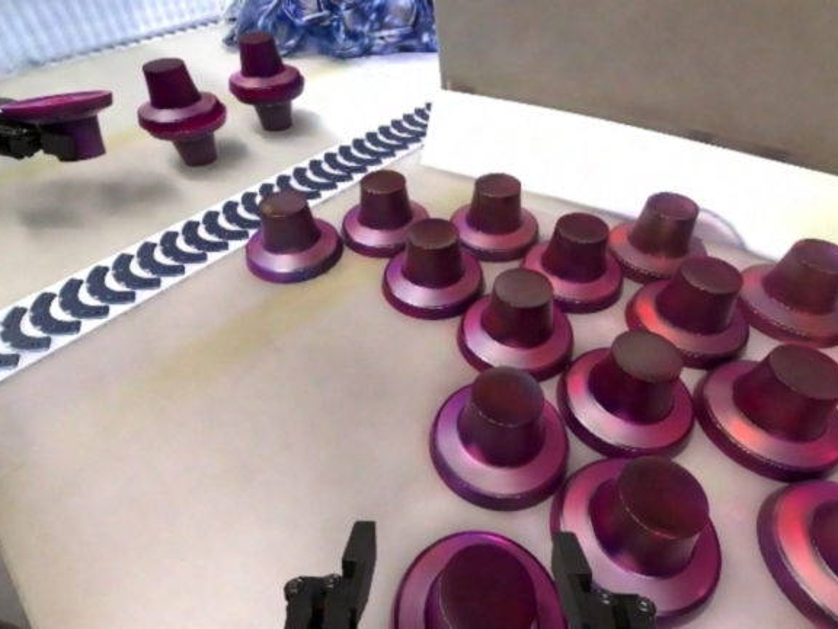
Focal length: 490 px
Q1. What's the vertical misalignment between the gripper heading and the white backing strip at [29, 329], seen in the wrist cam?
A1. 29 mm up

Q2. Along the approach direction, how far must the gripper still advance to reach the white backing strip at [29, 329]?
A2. 170 mm

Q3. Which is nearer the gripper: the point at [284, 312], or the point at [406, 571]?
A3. the point at [406, 571]

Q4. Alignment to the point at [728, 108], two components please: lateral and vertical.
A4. 191 mm right, 181 mm up

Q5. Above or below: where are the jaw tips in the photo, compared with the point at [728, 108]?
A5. below

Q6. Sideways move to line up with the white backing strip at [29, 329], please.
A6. 297 mm left

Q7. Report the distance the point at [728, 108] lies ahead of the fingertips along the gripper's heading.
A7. 236 mm

